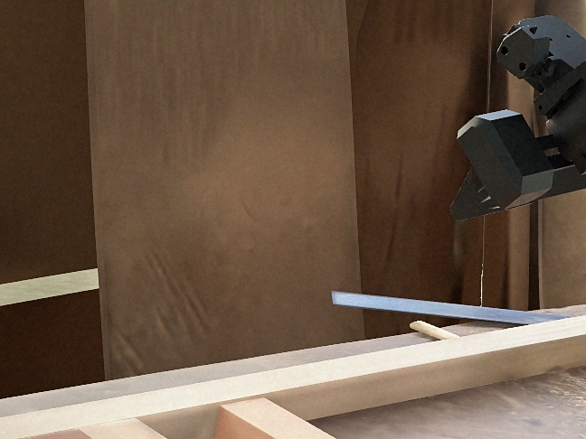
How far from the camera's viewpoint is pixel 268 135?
2.715 metres

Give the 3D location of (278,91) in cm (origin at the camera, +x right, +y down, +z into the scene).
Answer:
(-1.8, -16.8, 271.5)

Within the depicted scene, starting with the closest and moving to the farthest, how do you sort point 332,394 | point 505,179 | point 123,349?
point 505,179, point 332,394, point 123,349

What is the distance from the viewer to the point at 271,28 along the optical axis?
8.843 feet

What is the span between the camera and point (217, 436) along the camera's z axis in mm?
1612

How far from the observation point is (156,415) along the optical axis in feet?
5.143

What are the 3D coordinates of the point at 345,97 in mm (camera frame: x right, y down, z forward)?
(71, -164, 2780)

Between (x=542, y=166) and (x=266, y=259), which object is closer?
(x=542, y=166)

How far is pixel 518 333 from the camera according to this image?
73.21 inches

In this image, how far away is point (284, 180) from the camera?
2740mm

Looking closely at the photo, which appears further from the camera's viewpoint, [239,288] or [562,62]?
[239,288]

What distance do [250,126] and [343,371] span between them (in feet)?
3.366

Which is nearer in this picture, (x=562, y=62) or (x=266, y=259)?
(x=562, y=62)

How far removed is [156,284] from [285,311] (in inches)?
8.11

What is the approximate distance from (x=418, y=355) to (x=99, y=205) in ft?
2.974

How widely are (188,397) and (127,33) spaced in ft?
3.411

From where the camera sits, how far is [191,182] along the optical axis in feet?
8.722

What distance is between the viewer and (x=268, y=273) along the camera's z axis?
2747 mm

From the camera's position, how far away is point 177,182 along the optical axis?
8.683ft

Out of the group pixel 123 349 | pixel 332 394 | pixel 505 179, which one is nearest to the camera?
pixel 505 179

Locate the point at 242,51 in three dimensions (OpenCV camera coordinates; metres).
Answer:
(-0.065, -0.218, 2.674)

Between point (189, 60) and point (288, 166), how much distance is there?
213mm

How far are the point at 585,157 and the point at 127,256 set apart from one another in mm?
1305
